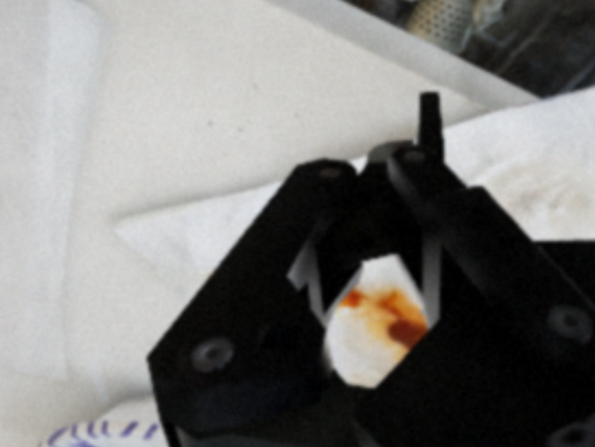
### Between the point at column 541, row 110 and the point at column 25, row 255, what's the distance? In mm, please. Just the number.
271

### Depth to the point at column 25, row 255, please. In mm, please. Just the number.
334

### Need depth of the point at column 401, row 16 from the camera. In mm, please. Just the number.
689

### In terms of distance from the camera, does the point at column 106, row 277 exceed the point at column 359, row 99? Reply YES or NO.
YES.

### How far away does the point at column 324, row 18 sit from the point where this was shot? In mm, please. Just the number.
222

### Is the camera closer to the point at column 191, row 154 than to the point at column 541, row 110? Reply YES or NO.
NO.

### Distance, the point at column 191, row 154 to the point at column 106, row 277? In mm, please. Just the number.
102

